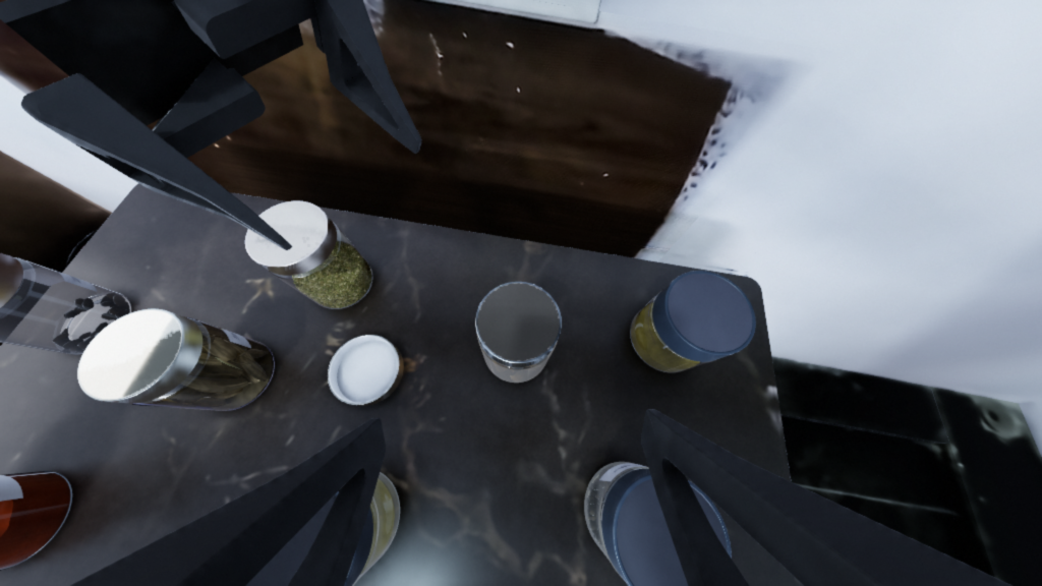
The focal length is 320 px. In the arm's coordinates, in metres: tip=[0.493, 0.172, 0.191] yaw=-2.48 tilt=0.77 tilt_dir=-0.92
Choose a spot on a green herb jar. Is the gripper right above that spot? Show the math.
Green herb jar: pixel (344, 287)
Spot straight below the gripper: (510, 429)
Gap right in the image ~ -0.191 m
Gap up in the image ~ 0.154 m
Image right, in the arm's axes = (cos(yaw), sin(yaw)) = (cos(-2.48), sin(-2.48)) = (-0.789, -0.614)
Image up, in the arm's axes = (-sin(yaw), cos(yaw)) = (0.614, -0.789)
Move = gap right * image right + gap up * image up = -0.191 * (-0.789, -0.614) + 0.154 * (0.614, -0.789) = (0.245, -0.004) m
New position = tip + move = (0.493, 0.172) + (0.245, -0.004) = (0.738, 0.168) m
Length of the move = sqrt(0.245**2 + (-0.004)**2) = 0.245 m
Lined up (within 0.02 m)? 0.245 >= 0.02, so no
